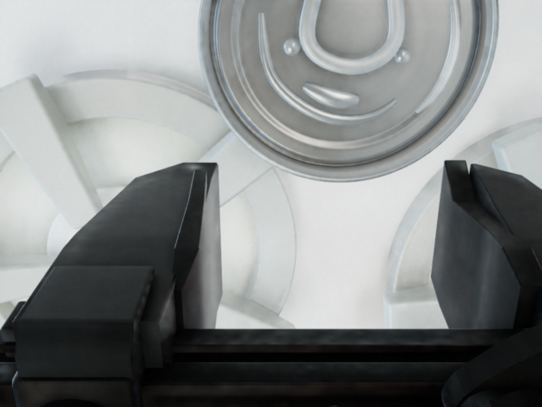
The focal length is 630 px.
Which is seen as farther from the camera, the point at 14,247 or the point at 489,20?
the point at 14,247

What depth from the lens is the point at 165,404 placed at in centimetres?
6.9

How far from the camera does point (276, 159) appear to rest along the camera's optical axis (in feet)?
0.497

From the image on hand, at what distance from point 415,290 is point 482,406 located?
189 millimetres

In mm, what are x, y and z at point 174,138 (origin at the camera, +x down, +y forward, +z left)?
(-23, 226, 35)

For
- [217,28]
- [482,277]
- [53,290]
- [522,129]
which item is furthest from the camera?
[522,129]

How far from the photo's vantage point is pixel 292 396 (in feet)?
0.224

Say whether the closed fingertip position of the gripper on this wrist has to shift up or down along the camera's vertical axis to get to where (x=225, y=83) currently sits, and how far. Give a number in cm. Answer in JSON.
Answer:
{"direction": "up", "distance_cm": 3.3}

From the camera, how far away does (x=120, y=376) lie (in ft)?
0.211

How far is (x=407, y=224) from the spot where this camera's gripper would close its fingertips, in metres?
0.139

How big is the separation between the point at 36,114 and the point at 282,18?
3.69 inches

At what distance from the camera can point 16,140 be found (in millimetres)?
199

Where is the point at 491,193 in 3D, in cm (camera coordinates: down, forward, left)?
(-0.2, 9.7, -3.4)

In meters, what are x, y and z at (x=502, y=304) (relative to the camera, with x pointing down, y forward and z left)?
(0.013, 0.081, -0.030)

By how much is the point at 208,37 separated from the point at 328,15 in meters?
0.028

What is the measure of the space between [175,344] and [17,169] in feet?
0.572

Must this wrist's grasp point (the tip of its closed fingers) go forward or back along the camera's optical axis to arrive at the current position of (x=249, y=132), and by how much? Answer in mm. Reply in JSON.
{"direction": "forward", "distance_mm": 43}

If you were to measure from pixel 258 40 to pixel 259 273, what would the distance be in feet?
0.378

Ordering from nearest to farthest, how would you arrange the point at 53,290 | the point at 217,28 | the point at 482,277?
the point at 53,290 → the point at 482,277 → the point at 217,28

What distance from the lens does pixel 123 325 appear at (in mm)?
64

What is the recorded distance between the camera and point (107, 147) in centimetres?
22.4

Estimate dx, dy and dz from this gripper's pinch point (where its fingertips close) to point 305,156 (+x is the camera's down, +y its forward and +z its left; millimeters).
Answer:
(-16, 46, 2)

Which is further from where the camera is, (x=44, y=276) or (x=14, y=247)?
(x=14, y=247)

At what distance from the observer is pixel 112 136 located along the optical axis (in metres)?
0.223

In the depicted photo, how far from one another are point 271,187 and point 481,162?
7.7 cm

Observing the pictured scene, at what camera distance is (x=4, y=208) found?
0.230m

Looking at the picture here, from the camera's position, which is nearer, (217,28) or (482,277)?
(482,277)
